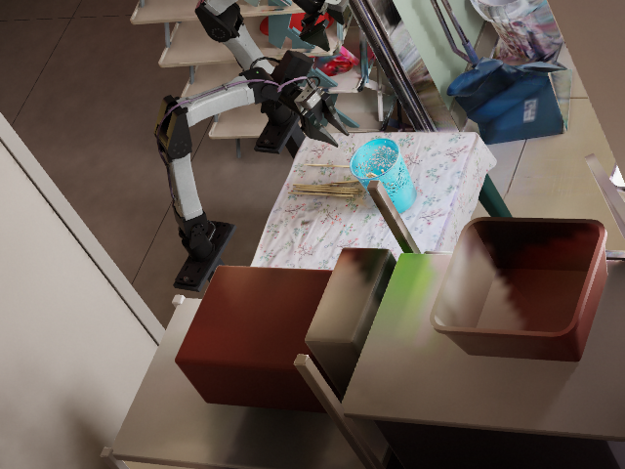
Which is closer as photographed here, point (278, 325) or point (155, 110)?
point (278, 325)

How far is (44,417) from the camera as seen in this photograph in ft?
12.05

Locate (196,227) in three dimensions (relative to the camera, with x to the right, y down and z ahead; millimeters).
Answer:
(-287, -18, 4576)

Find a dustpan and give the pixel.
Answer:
(520, 123)

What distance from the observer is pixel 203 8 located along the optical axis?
14.998ft

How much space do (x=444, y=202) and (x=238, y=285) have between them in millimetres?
1309

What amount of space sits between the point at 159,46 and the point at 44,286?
2.52 meters

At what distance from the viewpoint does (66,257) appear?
3.72 m

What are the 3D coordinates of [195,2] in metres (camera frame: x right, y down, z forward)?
(-0.317, -0.631, 5.024)

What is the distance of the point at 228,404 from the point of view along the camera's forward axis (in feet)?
10.76

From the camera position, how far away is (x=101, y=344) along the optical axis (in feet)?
12.55

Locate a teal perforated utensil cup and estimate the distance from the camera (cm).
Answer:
(399, 201), 450.1 cm

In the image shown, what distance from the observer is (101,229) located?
5604 mm

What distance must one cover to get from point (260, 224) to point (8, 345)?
6.009ft

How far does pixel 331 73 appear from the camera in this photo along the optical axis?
5.09 meters

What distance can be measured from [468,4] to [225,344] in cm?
232.7

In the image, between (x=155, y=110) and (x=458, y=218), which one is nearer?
(x=458, y=218)

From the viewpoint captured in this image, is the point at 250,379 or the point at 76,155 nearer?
the point at 250,379

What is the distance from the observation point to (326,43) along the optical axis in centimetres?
452.6
